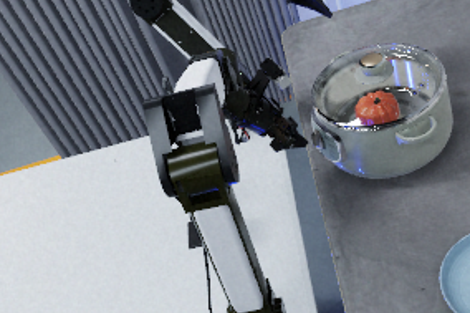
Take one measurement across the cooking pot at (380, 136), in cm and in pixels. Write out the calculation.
True size ≈ 24.4 cm
Endpoints: (319, 151), (453, 119)
Size in the image = sqrt((453 - 319)^2 + (151 - 119)^2) = 138 px
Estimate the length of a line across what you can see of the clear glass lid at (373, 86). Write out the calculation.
True size ≈ 23.5 cm
Endpoints: (314, 107), (442, 64)
Size in the image = sqrt((442 - 314)^2 + (107 - 64)^2) = 135 px
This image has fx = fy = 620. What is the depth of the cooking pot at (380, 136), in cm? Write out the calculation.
Depth = focal length * true size / size in the image = 620 * 24.4 / 138 = 109.6 cm
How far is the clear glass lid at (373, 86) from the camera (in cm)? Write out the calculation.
Depth = focal length * true size / size in the image = 620 * 23.5 / 135 = 107.9 cm
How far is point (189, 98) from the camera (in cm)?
71.0
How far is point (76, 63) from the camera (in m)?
2.325
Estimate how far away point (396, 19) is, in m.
1.474
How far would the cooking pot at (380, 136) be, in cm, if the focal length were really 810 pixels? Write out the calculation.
Depth = focal length * true size / size in the image = 810 * 24.4 / 138 = 143.2 cm
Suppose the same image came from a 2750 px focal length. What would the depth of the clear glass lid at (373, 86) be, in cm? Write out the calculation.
Depth = focal length * true size / size in the image = 2750 * 23.5 / 135 = 478.7 cm
